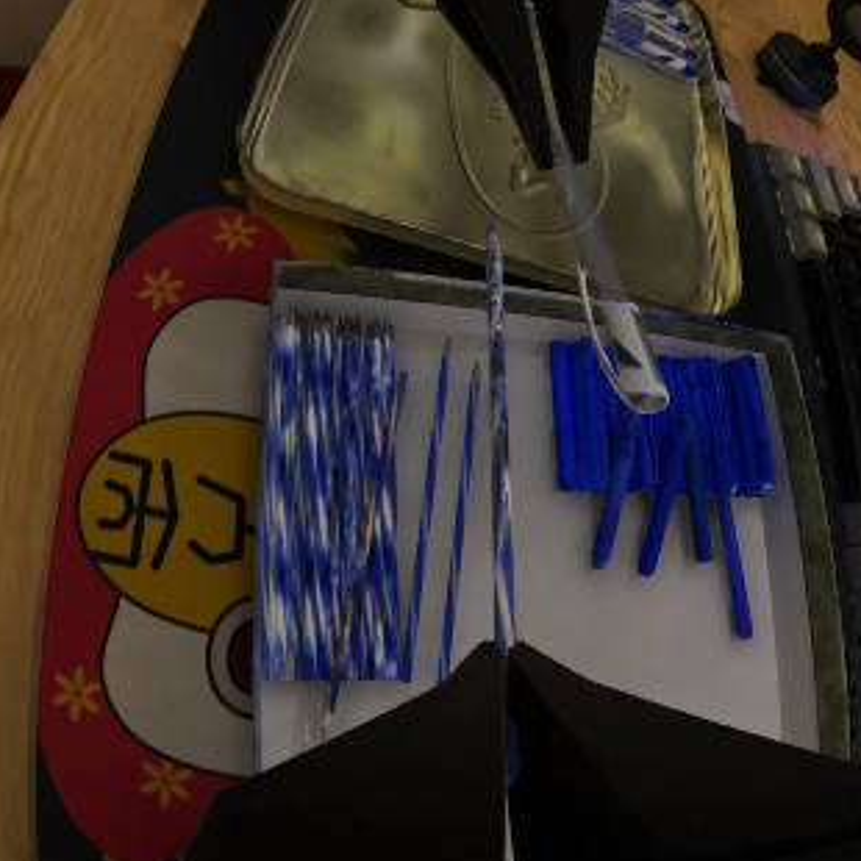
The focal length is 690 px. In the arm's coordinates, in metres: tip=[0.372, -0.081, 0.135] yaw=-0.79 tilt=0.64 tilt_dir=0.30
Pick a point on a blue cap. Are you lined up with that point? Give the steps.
Blue cap: at (587, 481)
Where the gripper would land if it went straight down: (381, 668)
Error right in the image ≈ 0.070 m
Error up in the image ≈ 0.062 m
Image right, in the arm's axes = (cos(yaw), sin(yaw)) = (cos(-0.79), sin(-0.79)) = (0.704, -0.710)
Image up, in the arm's axes = (-sin(yaw), cos(yaw)) = (0.710, 0.704)
Move = error right × image right + error up × image up = 0.070 × (0.704, -0.710) + 0.062 × (0.710, 0.704) = (0.093, -0.006) m
New position = tip + move = (0.372, -0.081) + (0.093, -0.006) = (0.465, -0.087) m
Distance to move = √(0.093² + (-0.006)²) = 0.093 m
Lined up (within 0.02 m)? 0.093 ≥ 0.02, so no
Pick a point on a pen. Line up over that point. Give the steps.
Pen: at (626, 320)
Where the gripper would land if it went straight down: (381, 668)
Error right in the image ≈ 0.043 m
Error up in the image ≈ 0.083 m
Image right, in the arm's axes = (cos(yaw), sin(yaw)) = (cos(-0.79), sin(-0.79)) = (0.704, -0.710)
Image up, in the arm's axes = (-sin(yaw), cos(yaw)) = (0.710, 0.704)
Move = error right × image right + error up × image up = 0.043 × (0.704, -0.710) + 0.083 × (0.710, 0.704) = (0.089, 0.028) m
New position = tip + move = (0.372, -0.081) + (0.089, 0.028) = (0.461, -0.053) m
Distance to move = √(0.089² + 0.028²) = 0.093 m
Lined up already (within 0.02 m)? 0.093 ≥ 0.02, so no
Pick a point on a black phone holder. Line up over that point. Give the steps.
Black phone holder: at (776, 68)
Where the gripper would land if it went straight down: (381, 668)
Error right in the image ≈ 0.237 m
Error up in the image ≈ 0.350 m
Image right, in the arm's axes = (cos(yaw), sin(yaw)) = (cos(-0.79), sin(-0.79)) = (0.704, -0.710)
Image up, in the arm's axes = (-sin(yaw), cos(yaw)) = (0.710, 0.704)
Move = error right × image right + error up × image up = 0.237 × (0.704, -0.710) + 0.350 × (0.710, 0.704) = (0.415, 0.078) m
New position = tip + move = (0.372, -0.081) + (0.415, 0.078) = (0.787, -0.003) m
Distance to move = √(0.415² + 0.078²) = 0.422 m
Lined up already (within 0.02 m)? 0.422 ≥ 0.02, so no
